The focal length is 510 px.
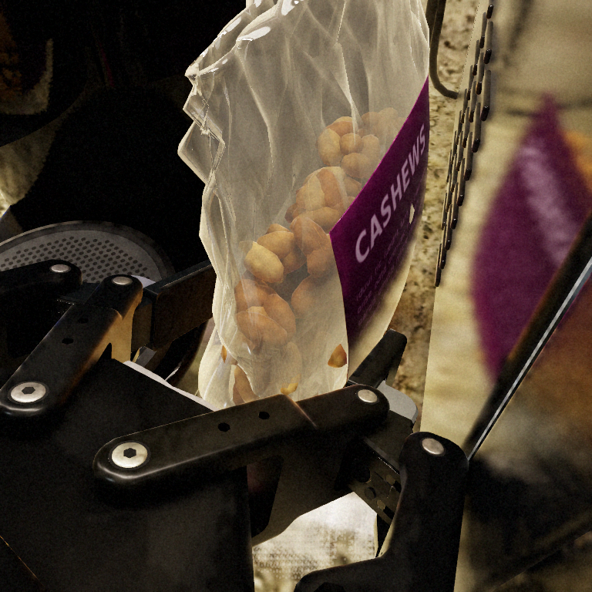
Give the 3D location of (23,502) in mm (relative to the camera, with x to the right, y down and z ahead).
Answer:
(-44, 34, 83)

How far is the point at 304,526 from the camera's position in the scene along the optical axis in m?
0.215

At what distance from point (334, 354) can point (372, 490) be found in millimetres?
75

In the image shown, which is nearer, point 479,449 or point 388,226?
point 479,449

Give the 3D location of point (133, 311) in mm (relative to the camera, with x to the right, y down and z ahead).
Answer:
(-46, 4, 143)

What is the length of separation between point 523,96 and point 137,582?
0.123 meters

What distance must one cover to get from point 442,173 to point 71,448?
0.319m

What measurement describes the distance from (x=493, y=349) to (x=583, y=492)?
5.0 centimetres

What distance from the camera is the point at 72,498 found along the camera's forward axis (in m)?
0.085

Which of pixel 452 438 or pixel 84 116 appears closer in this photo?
pixel 452 438

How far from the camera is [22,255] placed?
0.869 feet

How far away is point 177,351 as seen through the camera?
0.774 ft

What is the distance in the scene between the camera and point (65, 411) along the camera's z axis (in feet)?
0.328

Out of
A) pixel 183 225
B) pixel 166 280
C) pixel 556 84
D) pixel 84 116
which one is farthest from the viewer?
pixel 183 225

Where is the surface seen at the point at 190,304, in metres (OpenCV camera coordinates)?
(-0.036, 0.003, 0.173)

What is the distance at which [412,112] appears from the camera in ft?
0.596

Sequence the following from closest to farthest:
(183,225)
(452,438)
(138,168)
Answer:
(452,438) < (138,168) < (183,225)

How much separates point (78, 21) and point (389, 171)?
11.4 cm

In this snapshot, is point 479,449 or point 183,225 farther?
point 183,225

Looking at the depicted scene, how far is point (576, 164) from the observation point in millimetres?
68

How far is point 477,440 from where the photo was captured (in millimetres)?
109

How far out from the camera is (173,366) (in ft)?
0.759

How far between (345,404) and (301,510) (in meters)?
0.027
